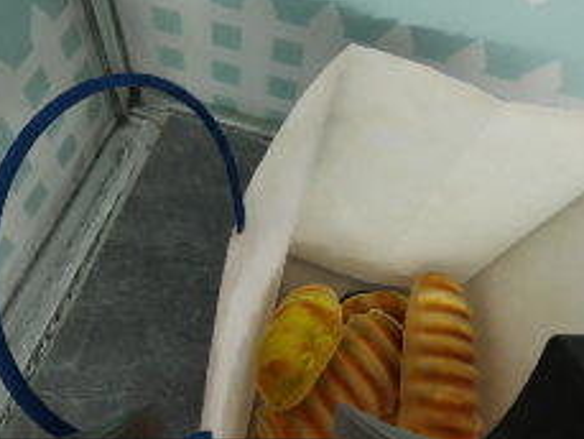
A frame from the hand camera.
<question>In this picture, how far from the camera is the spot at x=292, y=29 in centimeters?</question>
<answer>44.1 centimeters</answer>
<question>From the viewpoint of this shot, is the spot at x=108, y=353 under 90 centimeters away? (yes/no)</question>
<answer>yes</answer>
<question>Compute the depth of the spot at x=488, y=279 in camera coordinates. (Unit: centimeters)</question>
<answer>40.5 centimeters</answer>
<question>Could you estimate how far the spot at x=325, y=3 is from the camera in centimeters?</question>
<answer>40.9 centimeters</answer>
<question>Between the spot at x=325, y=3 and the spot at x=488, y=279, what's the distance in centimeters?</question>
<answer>24.8 centimeters</answer>
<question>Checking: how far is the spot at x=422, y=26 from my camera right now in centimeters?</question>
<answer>40.6 centimeters</answer>
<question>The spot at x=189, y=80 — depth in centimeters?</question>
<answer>53.7 centimeters</answer>
